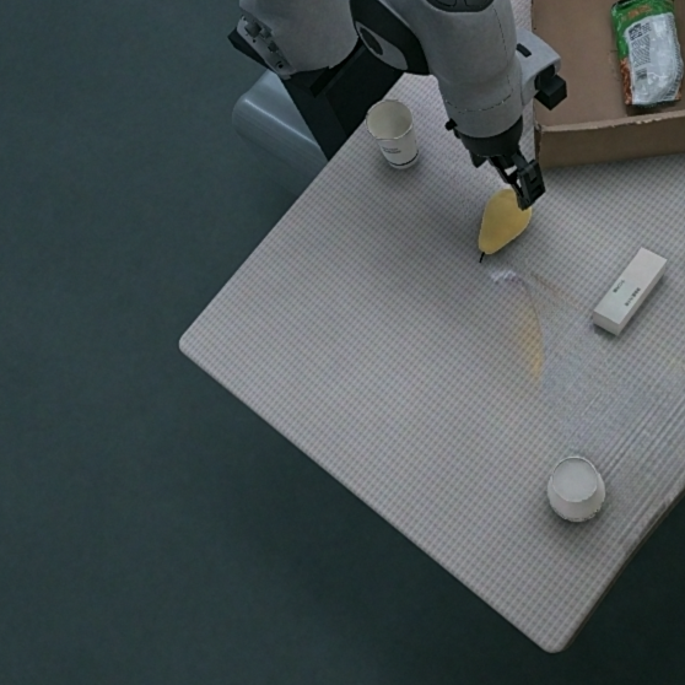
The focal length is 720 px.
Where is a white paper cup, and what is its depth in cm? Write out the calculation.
Pixel: (397, 122)
Opposite edges: (377, 103), (417, 160)
Apparent size = √((417 − 377)² + (160 − 103)²) = 70 px
Real size ≈ 10.3 cm
Depth = focal length × real size / apparent size = 720 × 10.3 / 70 = 105.9 cm
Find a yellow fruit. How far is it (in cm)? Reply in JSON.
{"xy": [495, 228], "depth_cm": 100.0}
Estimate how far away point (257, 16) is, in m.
1.130
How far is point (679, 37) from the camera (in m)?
1.085
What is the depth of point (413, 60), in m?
0.701
